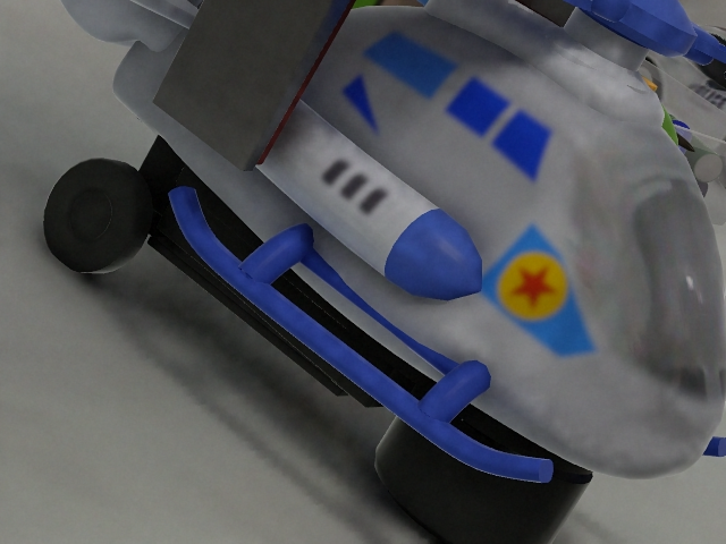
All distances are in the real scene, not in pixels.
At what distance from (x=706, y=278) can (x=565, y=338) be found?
36 millimetres

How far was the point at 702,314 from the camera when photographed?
1.296ft

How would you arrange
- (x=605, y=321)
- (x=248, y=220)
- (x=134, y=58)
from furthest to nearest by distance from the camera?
1. (x=134, y=58)
2. (x=248, y=220)
3. (x=605, y=321)

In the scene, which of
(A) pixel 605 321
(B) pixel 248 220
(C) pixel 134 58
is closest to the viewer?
(A) pixel 605 321

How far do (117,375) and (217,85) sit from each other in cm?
5.8

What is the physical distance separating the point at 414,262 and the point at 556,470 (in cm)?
5.5

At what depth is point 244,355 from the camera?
449 millimetres

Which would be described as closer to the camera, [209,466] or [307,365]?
[209,466]

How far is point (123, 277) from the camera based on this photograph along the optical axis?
452 mm

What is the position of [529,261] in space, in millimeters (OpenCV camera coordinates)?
(30, -2, 382)

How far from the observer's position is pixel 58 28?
0.62 meters

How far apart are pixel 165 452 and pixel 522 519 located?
7.2 cm

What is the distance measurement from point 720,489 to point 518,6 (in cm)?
18.6

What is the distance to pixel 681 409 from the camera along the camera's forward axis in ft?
1.27

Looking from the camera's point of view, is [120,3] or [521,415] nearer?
[521,415]

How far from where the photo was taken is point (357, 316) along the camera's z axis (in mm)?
396

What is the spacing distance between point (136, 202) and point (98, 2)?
0.168ft

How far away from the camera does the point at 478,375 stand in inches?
14.90

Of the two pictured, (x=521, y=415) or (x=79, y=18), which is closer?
(x=521, y=415)

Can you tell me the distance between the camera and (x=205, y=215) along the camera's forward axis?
1.426 feet

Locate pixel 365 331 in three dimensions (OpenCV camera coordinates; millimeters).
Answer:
(1, 11, 400)

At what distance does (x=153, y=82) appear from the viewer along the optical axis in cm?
44.5

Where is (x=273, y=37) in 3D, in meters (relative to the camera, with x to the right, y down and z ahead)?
(-0.016, -0.042, 0.384)
